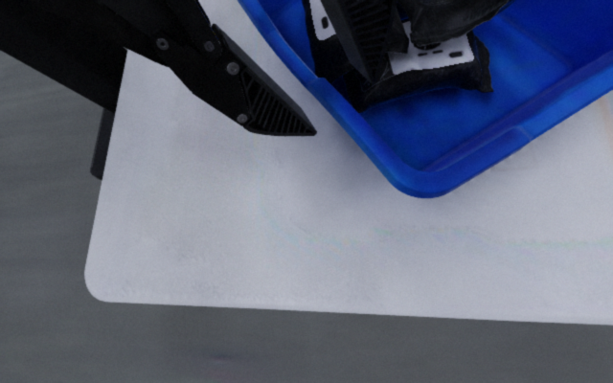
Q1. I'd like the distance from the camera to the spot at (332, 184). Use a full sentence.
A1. Seen from the camera, the spot at (332, 184) lies at a depth of 9.0 inches.

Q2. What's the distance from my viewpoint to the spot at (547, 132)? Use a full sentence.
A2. The spot at (547, 132) lies at roughly 7.9 inches from the camera.

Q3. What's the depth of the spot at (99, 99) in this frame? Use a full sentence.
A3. From where the picture was taken, the spot at (99, 99) is about 29.8 inches away.

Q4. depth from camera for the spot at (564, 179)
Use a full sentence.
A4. The distance from the camera to the spot at (564, 179) is 7.5 inches.

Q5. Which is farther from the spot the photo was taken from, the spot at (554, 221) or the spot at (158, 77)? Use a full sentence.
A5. Comparing the spot at (158, 77) and the spot at (554, 221), the more distant object is the spot at (158, 77).

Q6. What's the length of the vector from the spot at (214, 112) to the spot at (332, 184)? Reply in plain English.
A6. Straight-line distance, the spot at (214, 112) to the spot at (332, 184): 6.9 inches.

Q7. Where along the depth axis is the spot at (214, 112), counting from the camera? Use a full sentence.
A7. From the lens, the spot at (214, 112) is about 11.0 inches away.

